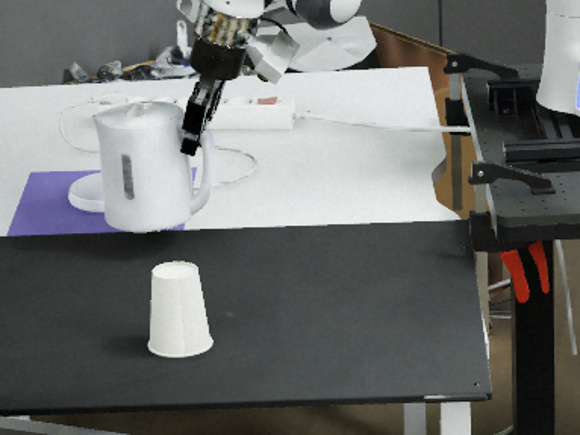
(1) Am I right that the white power strip near x=238, y=118 is closer to the camera than the white paper cup near x=176, y=340, or not?
(A) No (B) Yes
Solution: A
(2) Nearer to camera: point x=68, y=73, or point x=135, y=406?
(A) point x=135, y=406 (B) point x=68, y=73
Solution: A
(3) Report the depth value at the white electric kettle near x=143, y=190.
(A) 6.0 ft (B) 12.5 ft (C) 53.7 ft (D) 25.9 ft
Solution: B
(4) Judge whether point x=303, y=393 lies more than 5.5 ft away from the camera.
(A) No (B) Yes
Solution: B
(5) For this photo, is point x=326, y=344 or point x=90, y=175 closer to the camera?
(A) point x=90, y=175 (B) point x=326, y=344
Solution: B
(6) how about point x=209, y=237, is it farther than 7 ft from the camera
(A) Yes (B) No
Solution: A
(7) Point x=439, y=97 — depth?
(A) 17.3 ft (B) 37.2 ft (C) 79.7 ft (D) 8.1 ft
Solution: A
